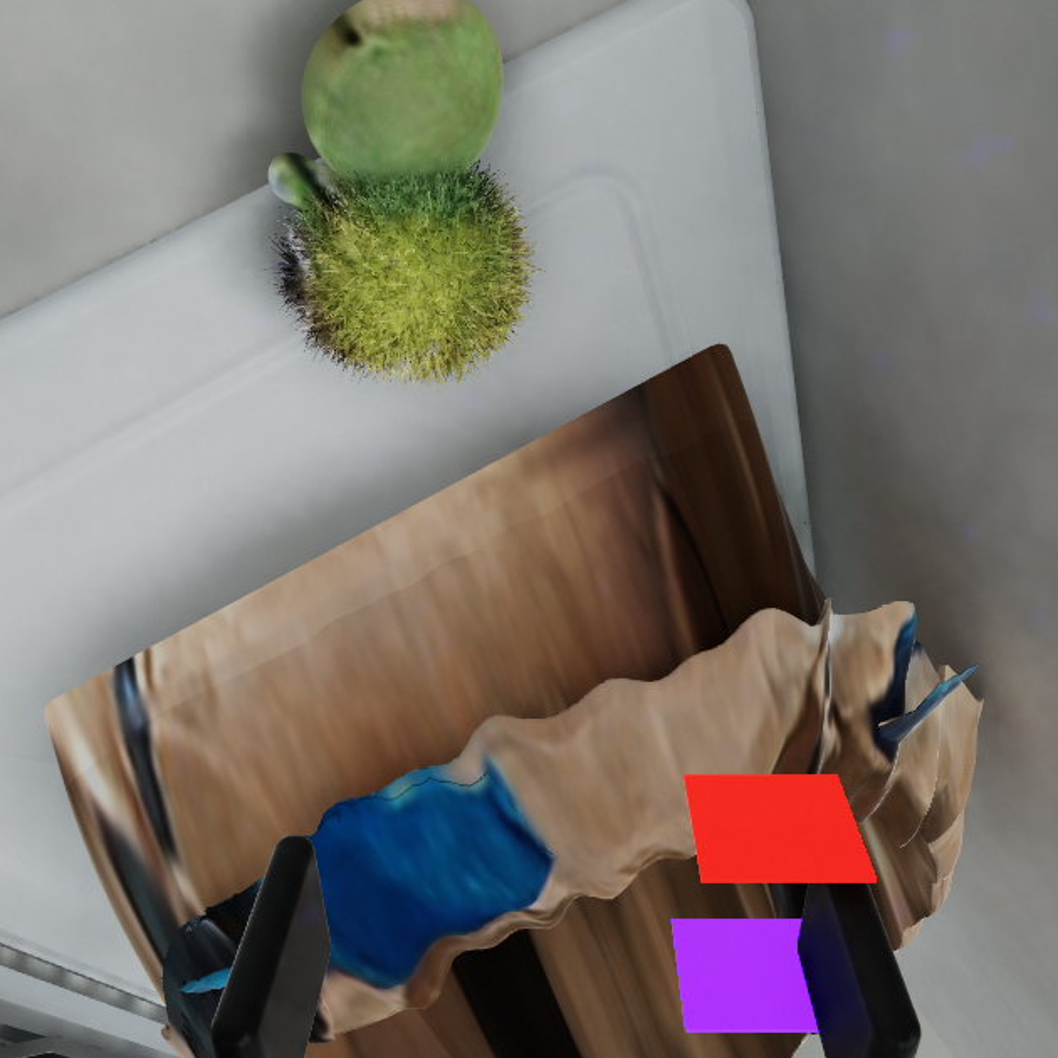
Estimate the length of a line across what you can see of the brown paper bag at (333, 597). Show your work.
Physical size ≈ 20.9 cm
Edges: (53, 747), (742, 380)
Apparent size = √((742 - 53)² + (747 - 380)²) = 781 px
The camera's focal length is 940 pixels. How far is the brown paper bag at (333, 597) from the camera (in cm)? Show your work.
Depth = focal length · physical size / apparent size = 940 · 20.9 / 781 = 25.2 cm
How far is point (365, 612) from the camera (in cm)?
24.4
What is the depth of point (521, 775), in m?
0.197
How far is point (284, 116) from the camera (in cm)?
18.7
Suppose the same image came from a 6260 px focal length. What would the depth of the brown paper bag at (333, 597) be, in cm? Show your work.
Depth = focal length · physical size / apparent size = 6260 · 20.9 / 781 = 167.5 cm
